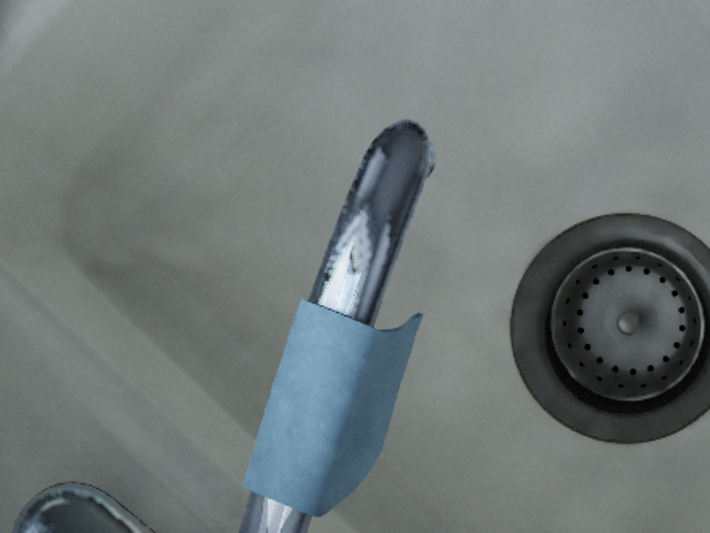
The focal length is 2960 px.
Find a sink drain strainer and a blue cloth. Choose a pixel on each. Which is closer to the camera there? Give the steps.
Sink drain strainer: at (615, 301), depth ≈ 153.4 cm
Blue cloth: at (318, 386), depth ≈ 118.2 cm
Depths: 118.2 < 153.4
Closer to the camera: blue cloth
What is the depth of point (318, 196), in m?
1.530
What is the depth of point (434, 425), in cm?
150.2
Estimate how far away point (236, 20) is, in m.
1.515
